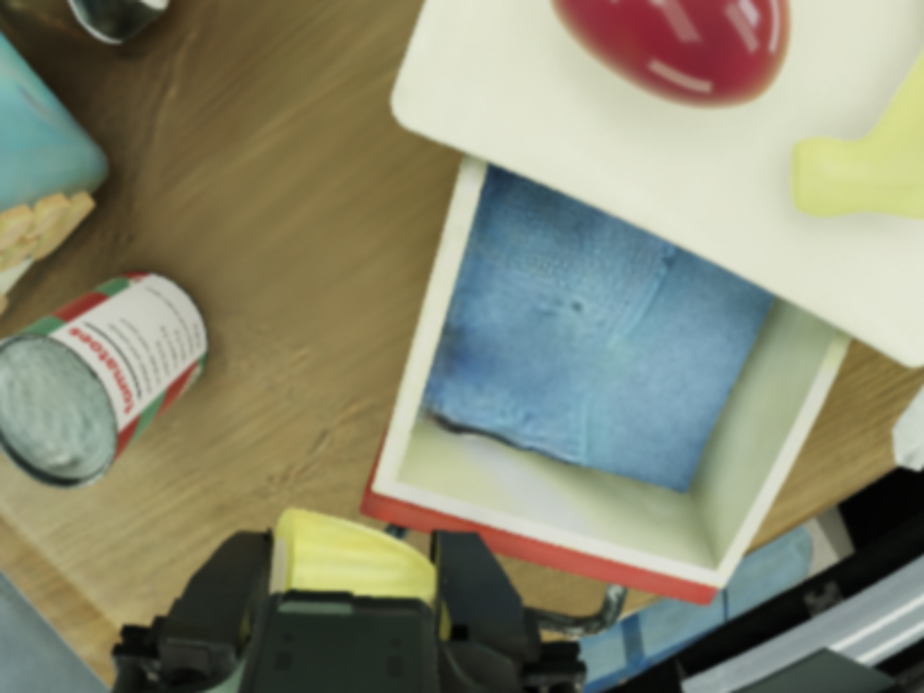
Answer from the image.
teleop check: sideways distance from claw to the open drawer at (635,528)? It comes to 0.08 m to the right.
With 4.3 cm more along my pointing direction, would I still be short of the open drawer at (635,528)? no
